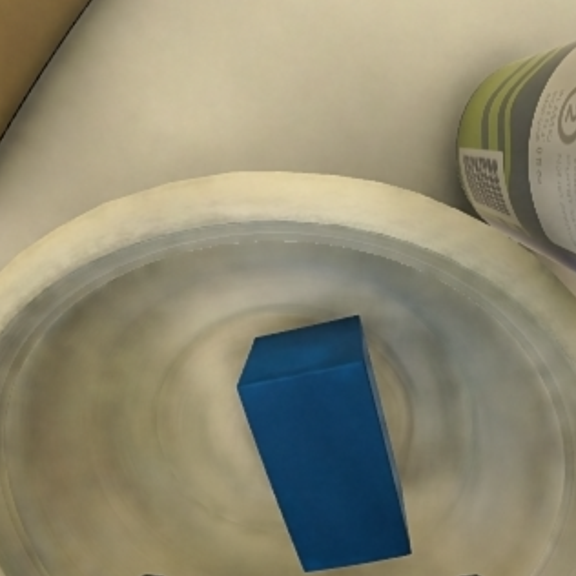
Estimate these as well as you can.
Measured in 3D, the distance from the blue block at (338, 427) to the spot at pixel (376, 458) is 12 mm.
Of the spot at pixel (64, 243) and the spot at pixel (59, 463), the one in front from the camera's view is the spot at pixel (64, 243).
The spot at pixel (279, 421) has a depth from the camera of 124 mm.
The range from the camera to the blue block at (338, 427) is 124 mm.
